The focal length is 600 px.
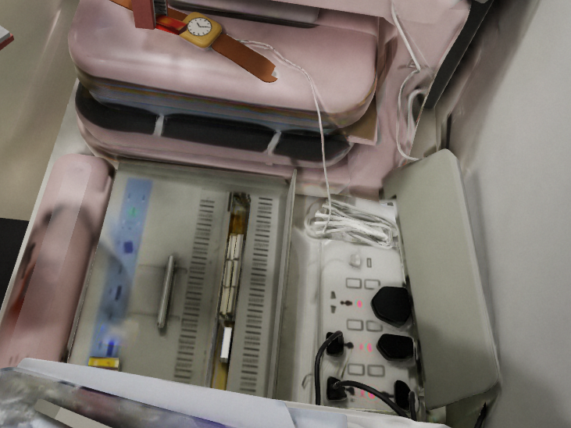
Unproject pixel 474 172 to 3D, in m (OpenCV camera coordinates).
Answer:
(0.250, -0.055, 0.808)

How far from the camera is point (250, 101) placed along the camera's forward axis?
0.730m

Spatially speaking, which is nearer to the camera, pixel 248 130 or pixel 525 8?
pixel 525 8

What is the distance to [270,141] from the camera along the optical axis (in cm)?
79.8

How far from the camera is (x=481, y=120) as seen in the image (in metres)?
0.805

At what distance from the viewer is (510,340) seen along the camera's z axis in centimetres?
64.9

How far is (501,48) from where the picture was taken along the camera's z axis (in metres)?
0.764

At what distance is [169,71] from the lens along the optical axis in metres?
0.711

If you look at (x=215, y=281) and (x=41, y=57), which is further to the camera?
(x=41, y=57)

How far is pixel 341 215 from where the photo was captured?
85.1 cm

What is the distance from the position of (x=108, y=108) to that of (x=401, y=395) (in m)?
0.525

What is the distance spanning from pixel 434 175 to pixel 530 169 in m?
0.154

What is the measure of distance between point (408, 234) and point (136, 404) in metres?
0.502

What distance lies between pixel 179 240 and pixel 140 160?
0.137 metres

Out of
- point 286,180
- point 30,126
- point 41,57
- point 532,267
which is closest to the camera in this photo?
point 532,267

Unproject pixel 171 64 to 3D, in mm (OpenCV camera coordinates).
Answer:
(-138, -180, 711)

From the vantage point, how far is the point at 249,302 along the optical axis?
0.764m
